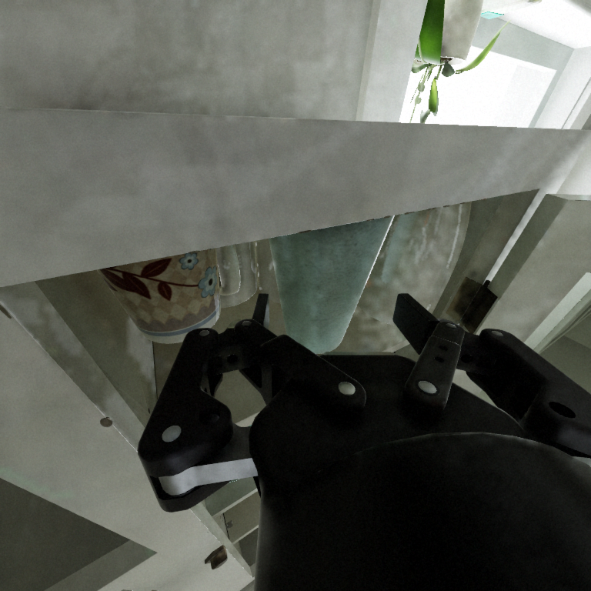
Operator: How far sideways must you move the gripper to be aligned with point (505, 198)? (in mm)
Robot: 157 to the right
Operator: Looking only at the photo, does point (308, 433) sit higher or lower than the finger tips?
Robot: lower
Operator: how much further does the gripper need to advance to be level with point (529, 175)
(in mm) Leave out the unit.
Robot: 23
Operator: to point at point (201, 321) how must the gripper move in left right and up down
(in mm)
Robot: 102 to the left; 26 down
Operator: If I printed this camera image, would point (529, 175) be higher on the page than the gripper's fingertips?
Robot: yes
